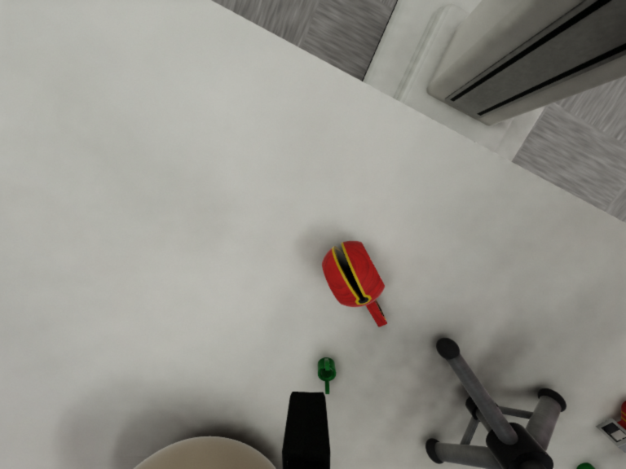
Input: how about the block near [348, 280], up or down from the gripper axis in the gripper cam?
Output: Up
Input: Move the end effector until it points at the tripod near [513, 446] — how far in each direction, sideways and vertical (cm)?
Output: 15.8 cm right / 11.3 cm down
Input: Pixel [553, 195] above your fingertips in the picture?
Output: Yes
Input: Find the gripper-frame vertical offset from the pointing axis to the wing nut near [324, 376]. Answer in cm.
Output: 9.6 cm down
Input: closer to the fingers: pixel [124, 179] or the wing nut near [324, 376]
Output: The wing nut near [324, 376]
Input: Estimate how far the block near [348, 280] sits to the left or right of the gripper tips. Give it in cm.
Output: 2.6 cm right
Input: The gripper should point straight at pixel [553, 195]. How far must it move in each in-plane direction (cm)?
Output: 20.7 cm right / 7.9 cm up
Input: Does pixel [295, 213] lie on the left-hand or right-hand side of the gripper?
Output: Left
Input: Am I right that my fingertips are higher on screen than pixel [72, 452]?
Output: Yes
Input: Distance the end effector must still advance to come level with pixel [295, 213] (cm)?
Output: 11.1 cm
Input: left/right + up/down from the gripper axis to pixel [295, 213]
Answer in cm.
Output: 1.3 cm left / 6.3 cm up
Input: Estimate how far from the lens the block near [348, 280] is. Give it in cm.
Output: 13.7 cm
